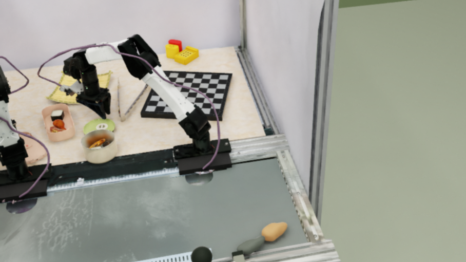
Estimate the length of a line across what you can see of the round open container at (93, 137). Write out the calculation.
True span: about 11.0 cm
Opposite edges: (83, 149), (115, 143)
Span in the image = sqrt((115 - 83)^2 + (149 - 143)^2) = 33 px
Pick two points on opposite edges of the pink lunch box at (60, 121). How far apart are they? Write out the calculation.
True span: about 11.4 cm
Opposite edges: (44, 126), (72, 119)
Span in the image = sqrt((72 - 44)^2 + (126 - 119)^2) = 29 px
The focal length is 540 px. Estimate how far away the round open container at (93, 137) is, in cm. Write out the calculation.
Distance = focal length * true span / span in the image = 540 * 11.0 / 33 = 180.0 cm
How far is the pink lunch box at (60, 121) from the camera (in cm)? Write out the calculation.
Distance = focal length * true span / span in the image = 540 * 11.4 / 29 = 212.3 cm
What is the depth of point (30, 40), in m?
2.39
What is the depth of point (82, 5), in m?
2.36
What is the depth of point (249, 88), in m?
2.31
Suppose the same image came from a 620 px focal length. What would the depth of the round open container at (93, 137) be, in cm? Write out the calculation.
Distance = focal length * true span / span in the image = 620 * 11.0 / 33 = 206.7 cm
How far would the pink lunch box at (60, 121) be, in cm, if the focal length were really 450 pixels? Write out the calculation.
Distance = focal length * true span / span in the image = 450 * 11.4 / 29 = 176.9 cm
